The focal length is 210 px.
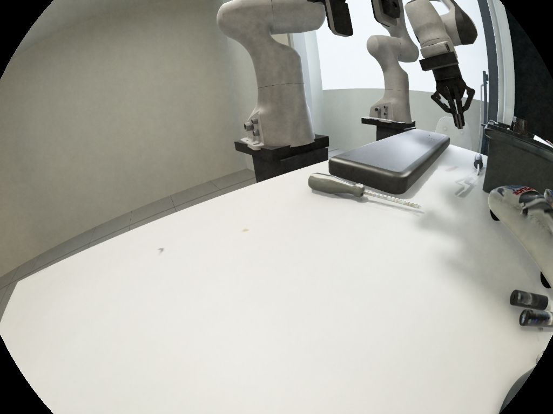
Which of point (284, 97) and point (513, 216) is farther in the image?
point (284, 97)

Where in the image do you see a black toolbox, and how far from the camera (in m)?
(498, 128), 0.165 m

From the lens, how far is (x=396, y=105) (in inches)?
27.14

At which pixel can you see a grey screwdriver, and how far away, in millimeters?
(328, 186), 258 millimeters

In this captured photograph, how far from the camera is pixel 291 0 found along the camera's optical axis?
0.291 meters

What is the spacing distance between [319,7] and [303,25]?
61mm

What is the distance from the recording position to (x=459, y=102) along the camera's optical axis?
31.3 centimetres

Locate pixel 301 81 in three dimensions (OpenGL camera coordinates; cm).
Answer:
(5.4, 27.8, -40.5)

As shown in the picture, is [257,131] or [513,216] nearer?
[513,216]

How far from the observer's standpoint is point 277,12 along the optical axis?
309 millimetres

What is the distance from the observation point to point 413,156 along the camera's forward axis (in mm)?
287

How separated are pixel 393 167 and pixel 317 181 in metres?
0.107

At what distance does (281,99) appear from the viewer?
0.406m

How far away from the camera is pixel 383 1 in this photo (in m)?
0.082

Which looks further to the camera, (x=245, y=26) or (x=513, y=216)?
(x=245, y=26)

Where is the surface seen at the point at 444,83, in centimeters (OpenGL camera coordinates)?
(40.2, 29.5, -32.4)

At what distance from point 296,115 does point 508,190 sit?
412mm

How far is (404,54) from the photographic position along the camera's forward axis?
58.3 centimetres

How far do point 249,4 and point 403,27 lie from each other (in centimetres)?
66.9
